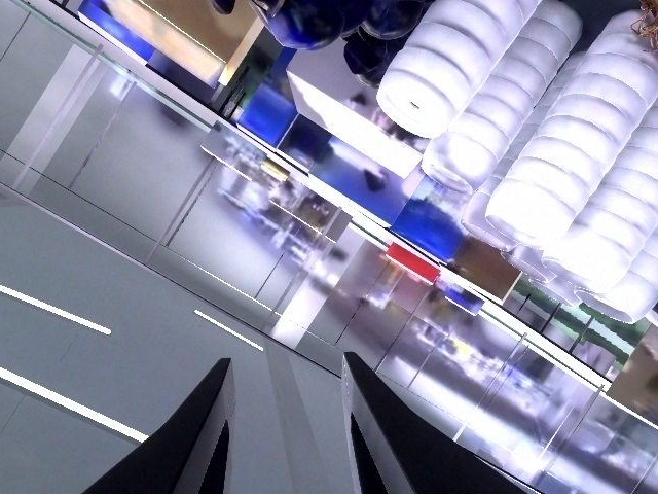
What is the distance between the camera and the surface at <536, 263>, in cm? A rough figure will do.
Around 75 cm
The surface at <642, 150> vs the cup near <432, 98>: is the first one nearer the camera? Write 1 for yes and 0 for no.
0
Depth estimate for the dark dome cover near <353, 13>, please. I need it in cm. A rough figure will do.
Around 57 cm
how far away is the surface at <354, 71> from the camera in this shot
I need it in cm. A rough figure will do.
Around 71 cm
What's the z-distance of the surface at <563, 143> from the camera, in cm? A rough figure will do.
Around 58 cm
